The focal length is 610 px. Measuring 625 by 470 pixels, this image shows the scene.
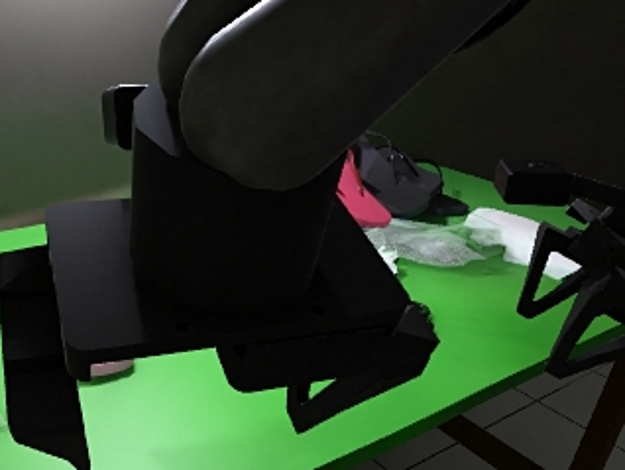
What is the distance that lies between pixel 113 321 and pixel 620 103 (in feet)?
6.115

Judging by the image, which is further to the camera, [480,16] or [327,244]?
[327,244]

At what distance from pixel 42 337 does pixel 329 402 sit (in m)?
0.112

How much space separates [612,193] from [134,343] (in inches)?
16.00

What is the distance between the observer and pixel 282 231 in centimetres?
15.3

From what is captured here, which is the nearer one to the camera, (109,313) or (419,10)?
(419,10)

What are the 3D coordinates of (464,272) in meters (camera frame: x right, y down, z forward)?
(0.185, 0.052, 0.808)

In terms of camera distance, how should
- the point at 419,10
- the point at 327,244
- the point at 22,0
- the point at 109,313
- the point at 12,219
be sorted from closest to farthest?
the point at 419,10 < the point at 109,313 < the point at 327,244 < the point at 22,0 < the point at 12,219

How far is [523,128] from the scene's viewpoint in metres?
1.539

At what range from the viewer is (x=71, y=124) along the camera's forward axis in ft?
2.661

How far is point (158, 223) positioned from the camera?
0.504 ft

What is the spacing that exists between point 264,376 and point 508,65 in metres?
1.352

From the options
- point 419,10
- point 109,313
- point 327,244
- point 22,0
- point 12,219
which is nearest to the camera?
point 419,10

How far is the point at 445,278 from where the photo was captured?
78.5 centimetres

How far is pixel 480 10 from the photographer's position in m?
0.122

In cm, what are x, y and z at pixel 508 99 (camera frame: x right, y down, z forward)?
(40.5, -27.9, 145.6)

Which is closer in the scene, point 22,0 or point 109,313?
point 109,313

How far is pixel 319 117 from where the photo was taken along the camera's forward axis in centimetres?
13.0

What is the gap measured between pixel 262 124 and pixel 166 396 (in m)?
0.413

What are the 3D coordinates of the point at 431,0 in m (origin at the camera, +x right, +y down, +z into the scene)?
(0.019, -0.040, 0.118)

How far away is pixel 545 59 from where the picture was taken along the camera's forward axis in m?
1.494

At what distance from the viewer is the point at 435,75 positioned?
1270 mm

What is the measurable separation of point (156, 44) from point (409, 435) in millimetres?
627
